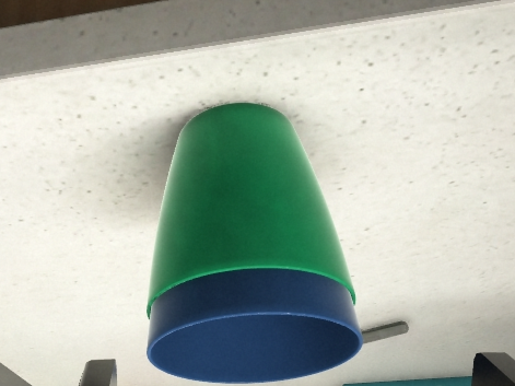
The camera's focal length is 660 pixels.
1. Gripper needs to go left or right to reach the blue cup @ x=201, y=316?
left
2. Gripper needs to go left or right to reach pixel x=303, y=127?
right
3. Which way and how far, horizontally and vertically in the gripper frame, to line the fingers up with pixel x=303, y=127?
28 millimetres to the right, 51 millimetres up
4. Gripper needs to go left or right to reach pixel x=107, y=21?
left
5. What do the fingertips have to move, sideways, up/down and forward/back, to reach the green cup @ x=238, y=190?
5 millimetres to the left, 33 millimetres up, 74 millimetres forward
